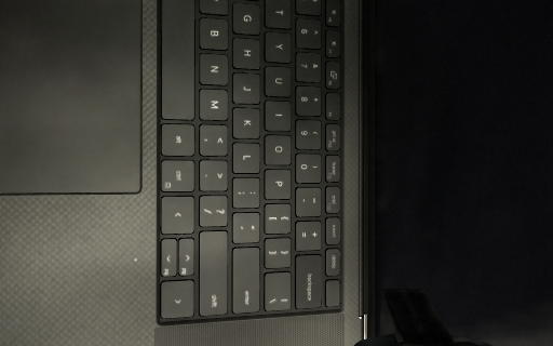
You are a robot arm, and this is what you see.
Checking: how far is the spot at (x=475, y=209) from my camera right now? Reply in plain English. I'd estimate 8.5 in.
What's the camera depth reading for the spot at (x=294, y=274)? Reply in plain English. 12.0 in, roughly.
Say whether the spot at (x=136, y=77) is located less than 25 in from the camera that shot this. yes
Estimate how far from the lens the spot at (x=75, y=109) is. Reply in plain English. Around 10.7 in.
Q: distance between the spot at (x=31, y=156) and the spot at (x=181, y=58)? Reply in plain English. Just about 3.6 in.
Give me the depth of the spot at (x=31, y=156). Reply in plain English. Roughly 10.5 in from the viewpoint.
Estimate depth: the spot at (x=181, y=58). Reply in plain English. 11.3 in, roughly.
